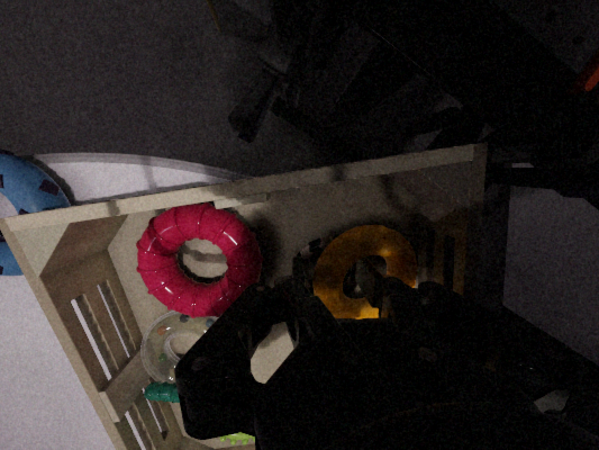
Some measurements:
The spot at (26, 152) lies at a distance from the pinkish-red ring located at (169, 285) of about 68 inches.
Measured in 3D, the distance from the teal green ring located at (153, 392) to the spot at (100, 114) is 58 inches.
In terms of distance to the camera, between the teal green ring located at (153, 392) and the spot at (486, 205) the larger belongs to the spot at (486, 205).
